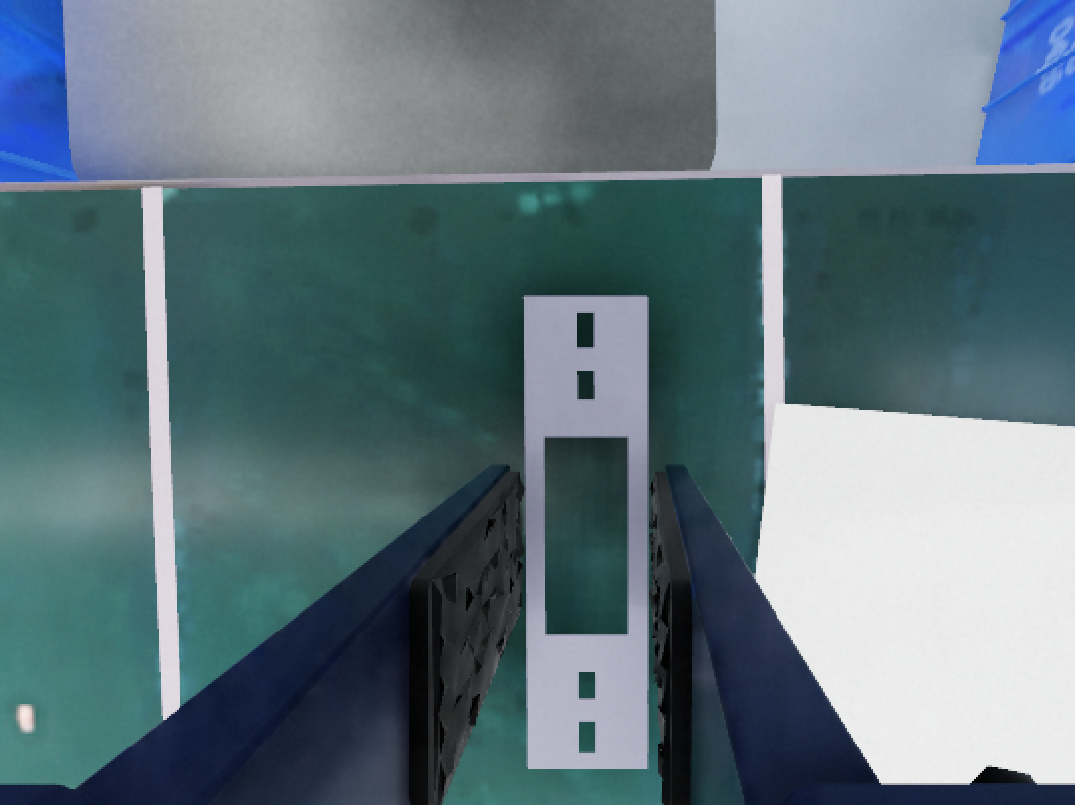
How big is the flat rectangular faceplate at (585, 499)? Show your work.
Real span ≈ 8.4 cm
Endpoints: (585, 297), (585, 769)
Span in the image = 769 − 297 = 472 px
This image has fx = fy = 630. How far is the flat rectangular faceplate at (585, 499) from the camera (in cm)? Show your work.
Distance from the camera = focal length × real span / span in the image = 630 × 8.4 / 472 = 11.2 cm
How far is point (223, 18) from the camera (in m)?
0.50
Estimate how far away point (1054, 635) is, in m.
0.13
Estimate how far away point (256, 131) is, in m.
0.50
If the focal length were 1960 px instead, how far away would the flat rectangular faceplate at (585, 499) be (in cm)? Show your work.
Distance from the camera = focal length × real span / span in the image = 1960 × 8.4 / 472 = 34.9 cm
